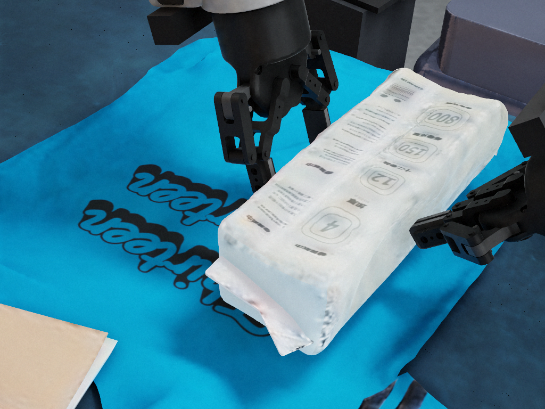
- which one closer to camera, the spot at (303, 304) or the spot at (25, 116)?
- The spot at (303, 304).
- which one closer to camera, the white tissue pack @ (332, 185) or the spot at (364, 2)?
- The white tissue pack @ (332, 185).
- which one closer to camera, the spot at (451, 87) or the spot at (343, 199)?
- The spot at (343, 199).
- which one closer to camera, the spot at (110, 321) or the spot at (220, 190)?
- The spot at (110, 321).
